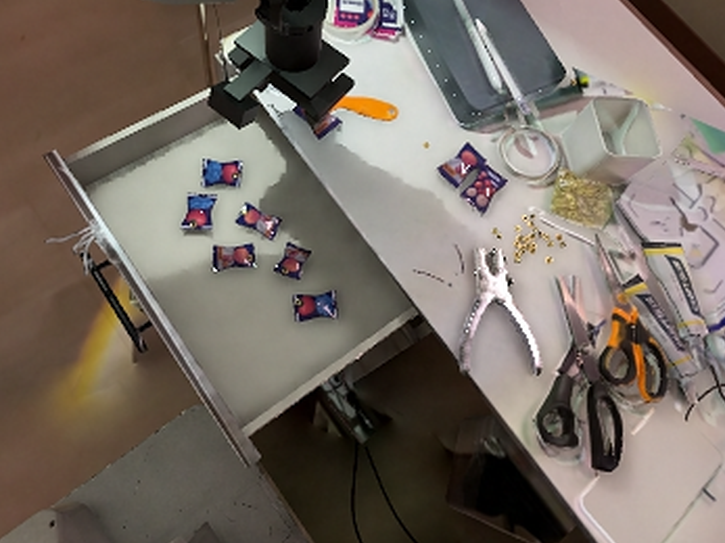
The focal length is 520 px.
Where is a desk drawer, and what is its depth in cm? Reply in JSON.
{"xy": [164, 151], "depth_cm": 75.0}
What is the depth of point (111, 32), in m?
1.567
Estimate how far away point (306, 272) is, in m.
0.719
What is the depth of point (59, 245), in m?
1.336
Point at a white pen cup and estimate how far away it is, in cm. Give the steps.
Position in the image: (596, 143)
Edges: (596, 98), (623, 181)
Span in pixels = sqrt((623 - 596)**2 + (181 - 98)**2) = 87 px
Real span ~ 11.7 cm
Distance = focal length * real span / span in pixels = 520 * 11.7 / 87 = 69.9 cm
